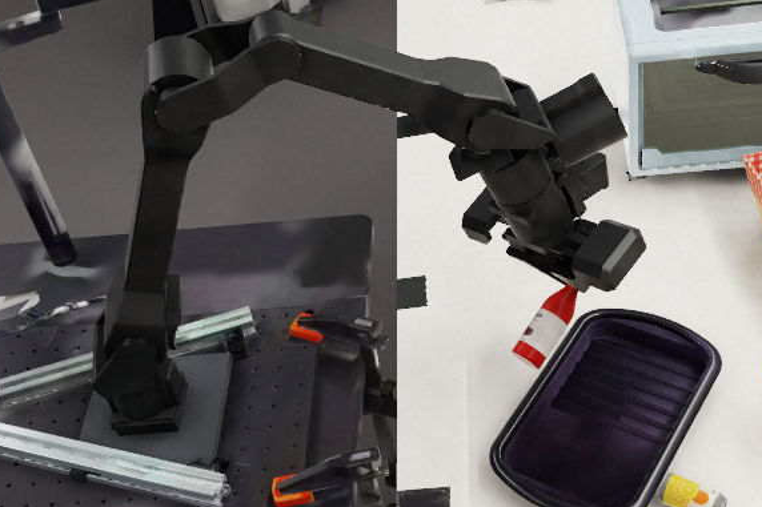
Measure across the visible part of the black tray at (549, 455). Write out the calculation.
Actual size ≈ 15.2 cm
Edge pixels: (538, 376), (676, 451)
Size in the image = √((676 - 538)² + (451 - 376)²) = 157 px
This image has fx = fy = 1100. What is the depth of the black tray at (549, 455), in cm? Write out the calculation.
Depth = focal length × actual size / size in the image = 1100 × 15.2 / 157 = 106.5 cm
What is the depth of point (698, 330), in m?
1.144
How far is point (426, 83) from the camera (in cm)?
88.8
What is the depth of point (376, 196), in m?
2.568
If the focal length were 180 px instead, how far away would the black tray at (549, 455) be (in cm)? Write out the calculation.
Depth = focal length × actual size / size in the image = 180 × 15.2 / 157 = 17.4 cm
